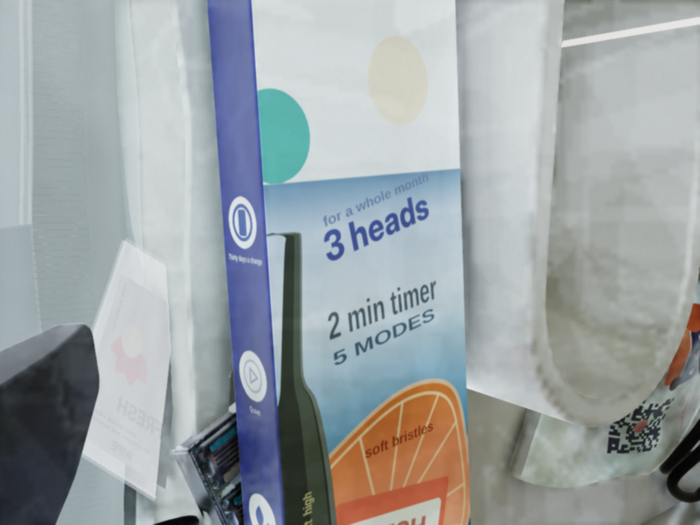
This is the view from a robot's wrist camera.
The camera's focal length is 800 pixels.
Estimate how far from the lens the surface at [48, 343] is.
A: 101 mm
B: 36 mm
C: 167 mm
D: 61 mm
A

camera to the surface at [292, 392] distance pls
A: 471 mm
B: 215 mm
B

The surface at [245, 257] closer than 500 mm to the lens?
A: Yes
B: No
A

What depth would a depth sensor at the camera report for the surface at [55, 356]?
A: 97 mm
B: 66 mm
A

In three-dimensional space, how far apart are the surface at [423, 361] and the surface at [245, 257]?
A: 39 mm
B: 74 mm
B

